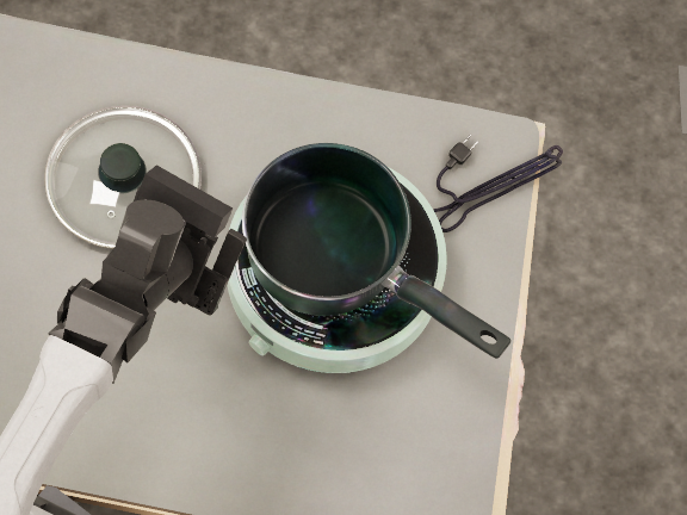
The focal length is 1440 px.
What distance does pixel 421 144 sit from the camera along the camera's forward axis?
1.89 meters

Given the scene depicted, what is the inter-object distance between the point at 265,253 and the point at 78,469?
1.119 ft

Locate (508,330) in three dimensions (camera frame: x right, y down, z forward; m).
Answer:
(0.207, 0.092, 1.809)

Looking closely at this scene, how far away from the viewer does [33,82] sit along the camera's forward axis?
1887 mm

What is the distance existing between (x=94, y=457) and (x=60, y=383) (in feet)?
1.41

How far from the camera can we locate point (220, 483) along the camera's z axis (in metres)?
1.72

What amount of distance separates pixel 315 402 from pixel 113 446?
0.25 metres

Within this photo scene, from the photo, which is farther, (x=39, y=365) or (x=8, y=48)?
(x=8, y=48)

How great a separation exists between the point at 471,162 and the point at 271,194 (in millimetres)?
289

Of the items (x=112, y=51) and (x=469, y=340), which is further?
(x=112, y=51)

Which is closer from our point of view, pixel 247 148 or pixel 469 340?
pixel 469 340

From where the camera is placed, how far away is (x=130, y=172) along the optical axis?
5.844 feet

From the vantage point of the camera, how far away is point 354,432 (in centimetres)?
175.2

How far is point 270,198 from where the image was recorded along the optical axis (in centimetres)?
176.1

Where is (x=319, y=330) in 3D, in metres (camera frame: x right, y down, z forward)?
(-0.029, 0.087, 1.718)

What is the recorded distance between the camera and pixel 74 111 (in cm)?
187.7

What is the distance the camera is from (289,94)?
6.246ft
